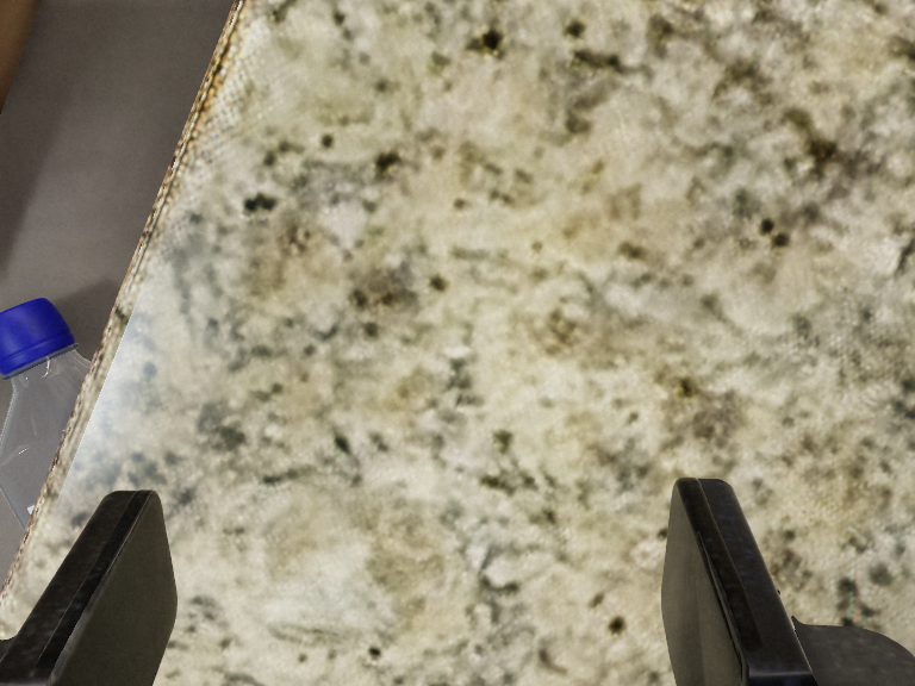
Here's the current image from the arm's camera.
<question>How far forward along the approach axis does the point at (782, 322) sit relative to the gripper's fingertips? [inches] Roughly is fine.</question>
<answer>5 in</answer>
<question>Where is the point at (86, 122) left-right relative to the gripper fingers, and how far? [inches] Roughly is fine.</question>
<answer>left 6 in</answer>
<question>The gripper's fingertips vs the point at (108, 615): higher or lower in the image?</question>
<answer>higher</answer>
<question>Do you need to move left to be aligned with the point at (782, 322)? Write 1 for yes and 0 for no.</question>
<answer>0</answer>
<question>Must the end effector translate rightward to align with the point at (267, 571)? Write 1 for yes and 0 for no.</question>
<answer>0</answer>
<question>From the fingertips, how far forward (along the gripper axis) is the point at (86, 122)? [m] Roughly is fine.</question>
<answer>0.28 m</answer>
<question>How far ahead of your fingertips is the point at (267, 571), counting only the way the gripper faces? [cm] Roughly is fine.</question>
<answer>12 cm</answer>
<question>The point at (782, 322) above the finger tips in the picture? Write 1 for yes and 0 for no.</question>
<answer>1</answer>
